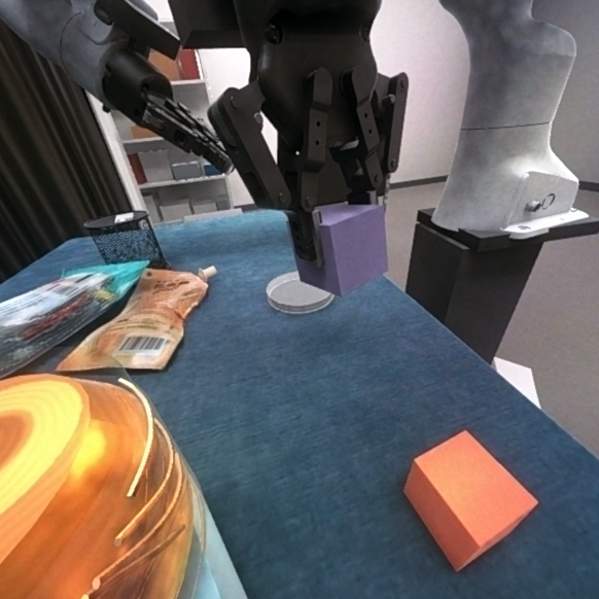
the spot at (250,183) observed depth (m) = 0.156
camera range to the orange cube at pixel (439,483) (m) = 0.123
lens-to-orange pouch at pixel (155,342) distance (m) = 0.261
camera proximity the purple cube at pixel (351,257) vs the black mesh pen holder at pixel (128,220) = purple cube
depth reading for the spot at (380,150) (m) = 1.144
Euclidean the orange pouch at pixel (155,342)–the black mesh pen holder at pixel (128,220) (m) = 0.209
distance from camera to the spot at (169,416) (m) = 0.203
